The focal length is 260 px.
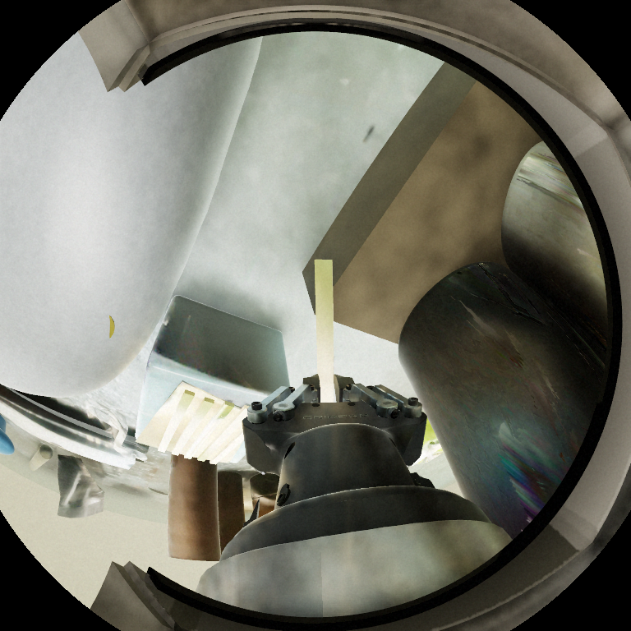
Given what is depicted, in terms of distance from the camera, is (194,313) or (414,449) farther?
(194,313)

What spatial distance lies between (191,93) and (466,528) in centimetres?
16.1

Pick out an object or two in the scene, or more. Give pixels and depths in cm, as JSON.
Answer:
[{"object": "pale blue-grey box", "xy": [191, 334], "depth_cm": 33.2}, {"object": "pale slat", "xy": [320, 265], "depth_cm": 21.1}]

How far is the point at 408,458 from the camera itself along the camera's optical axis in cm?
10.3

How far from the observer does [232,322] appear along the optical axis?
0.407 m

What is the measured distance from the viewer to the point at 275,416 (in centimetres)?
11.4

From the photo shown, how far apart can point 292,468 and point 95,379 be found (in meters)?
0.180

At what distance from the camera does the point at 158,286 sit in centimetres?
14.0

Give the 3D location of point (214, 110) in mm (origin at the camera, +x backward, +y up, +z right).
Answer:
(-99, 110, -55)

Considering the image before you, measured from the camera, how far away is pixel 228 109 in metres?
0.121

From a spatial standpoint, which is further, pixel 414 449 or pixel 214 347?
pixel 214 347

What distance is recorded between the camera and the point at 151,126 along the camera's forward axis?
69 millimetres

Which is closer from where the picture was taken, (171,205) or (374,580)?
(374,580)

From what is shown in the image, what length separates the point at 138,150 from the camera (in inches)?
2.83

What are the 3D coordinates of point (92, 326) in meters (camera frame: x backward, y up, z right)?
(-0.108, -0.006, -0.129)

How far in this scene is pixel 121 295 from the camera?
111 millimetres

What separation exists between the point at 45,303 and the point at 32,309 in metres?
0.016

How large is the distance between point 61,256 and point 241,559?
0.136 m
